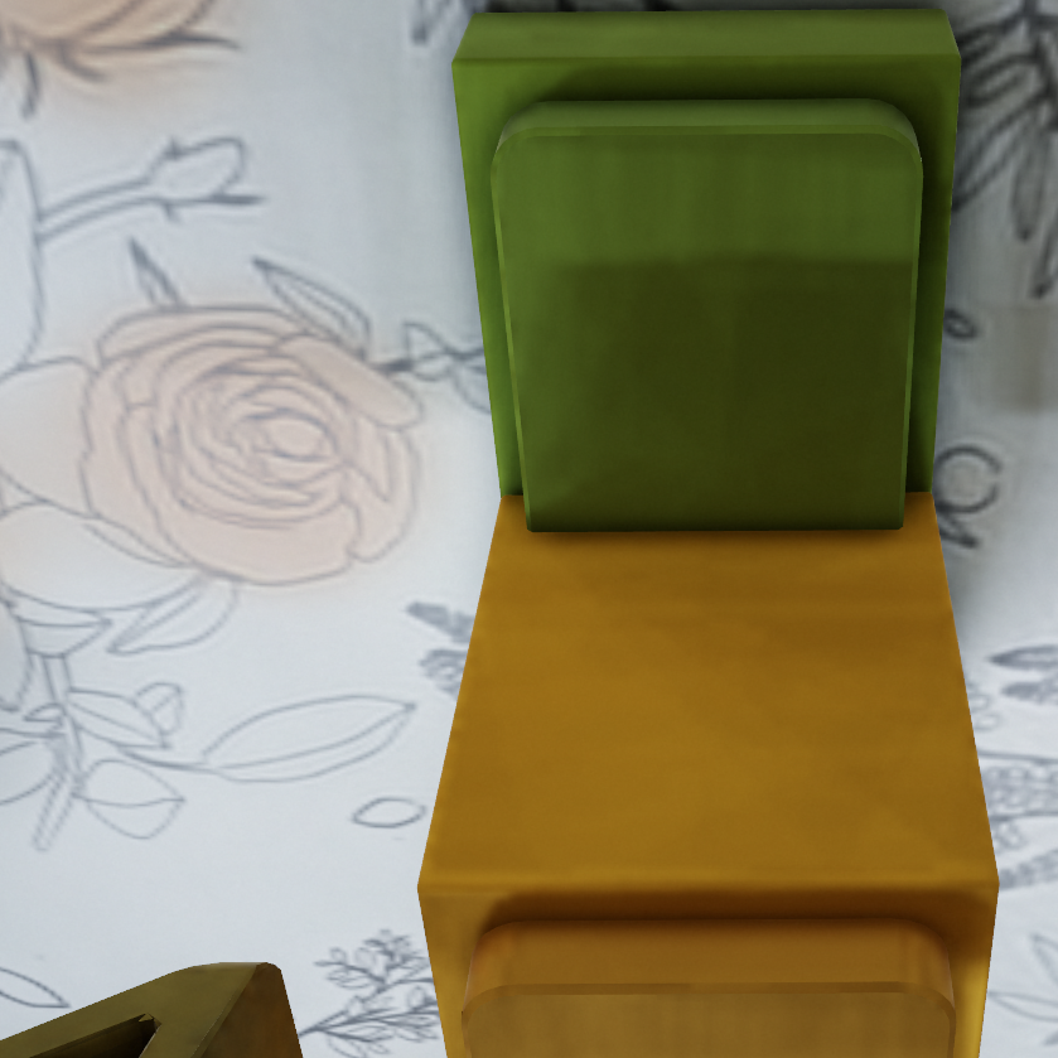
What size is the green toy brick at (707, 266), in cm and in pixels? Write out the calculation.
Real span ≈ 3.5 cm
Opposite edges: (705, 11), (710, 530)
Span in the image = √((710 - 705)² + (530 - 11)²) = 519 px
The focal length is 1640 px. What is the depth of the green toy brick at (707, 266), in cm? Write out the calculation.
Distance = focal length × real span / span in the image = 1640 × 3.5 / 519 = 11.1 cm
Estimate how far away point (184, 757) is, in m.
0.15
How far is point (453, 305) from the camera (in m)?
0.12
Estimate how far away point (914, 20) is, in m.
0.11
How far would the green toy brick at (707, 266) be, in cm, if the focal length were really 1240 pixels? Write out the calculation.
Distance = focal length × real span / span in the image = 1240 × 3.5 / 519 = 8.4 cm
